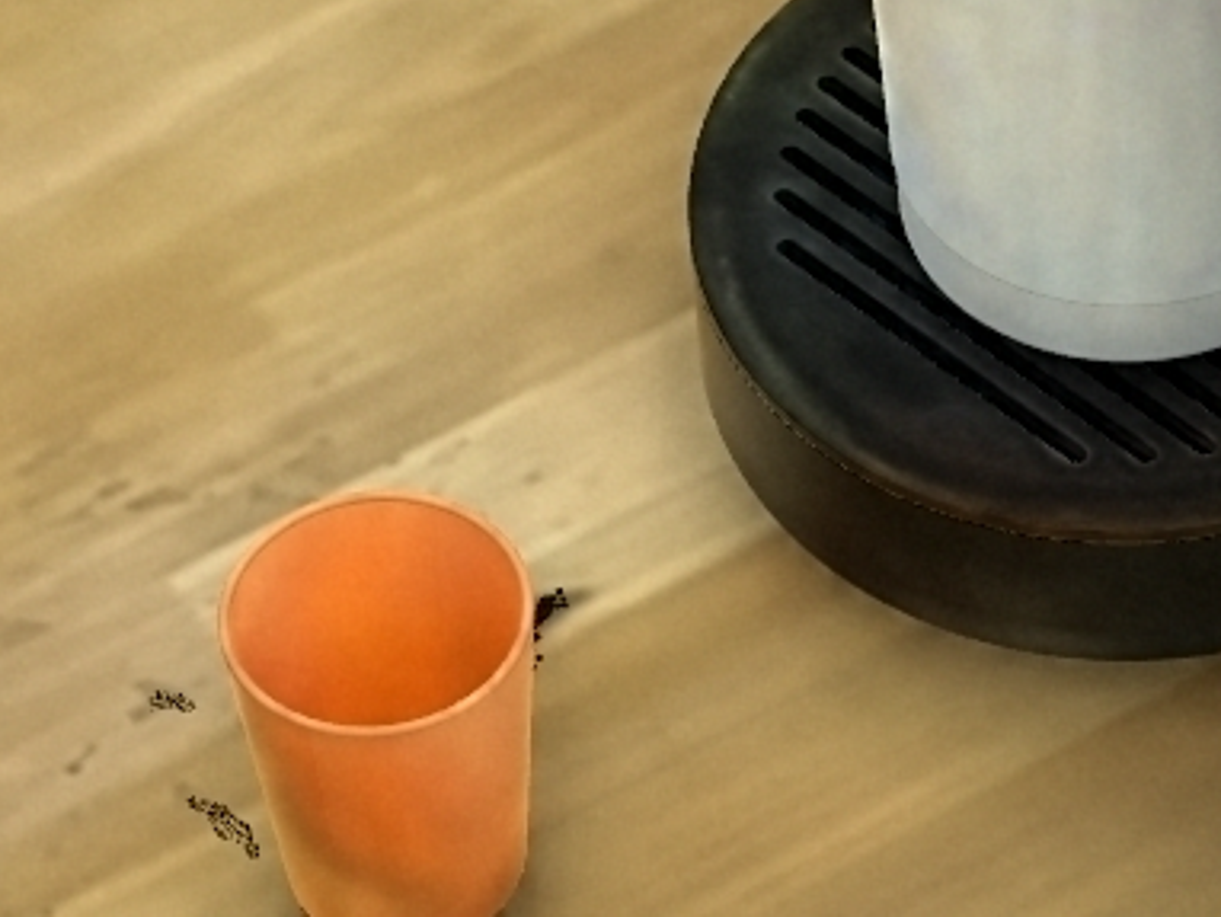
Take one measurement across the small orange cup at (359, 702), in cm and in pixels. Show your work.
Physical span ~ 3.8 cm
Opposite edges: (236, 702), (529, 702)
Span in the image = 529 - 236 = 293 px
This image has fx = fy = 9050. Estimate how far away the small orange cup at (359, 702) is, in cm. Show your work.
Depth = focal length * physical span / span in the image = 9050 * 3.8 / 293 = 117.4 cm
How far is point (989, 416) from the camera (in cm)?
122.0
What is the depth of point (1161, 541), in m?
1.208
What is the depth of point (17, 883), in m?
1.211
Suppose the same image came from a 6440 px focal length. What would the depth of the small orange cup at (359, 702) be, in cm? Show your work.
Depth = focal length * physical span / span in the image = 6440 * 3.8 / 293 = 83.5 cm
